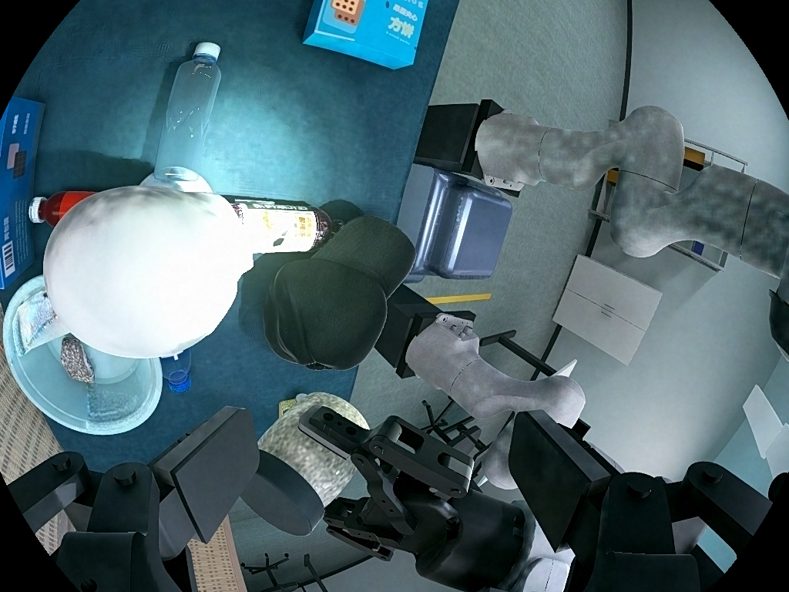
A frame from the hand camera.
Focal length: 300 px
<question>In this wrist-cam shot, should you move up or down to point straight at the black cap at <355, 267>?</question>
<answer>up</answer>
<question>How far is the black cap at <355, 267> from me, looking through this camera? Measure in cm. Just the number.</question>
<answer>41.1</answer>
<question>How far away from the fingertips is the clear bottle at <191, 105>? Measure in cm. Just the number.</question>
<answer>36.6</answer>
<question>How far must I push the gripper forward so the fingertips line up with pixel <493, 504>? Measure in cm. Just the number.</question>
<answer>6.7</answer>
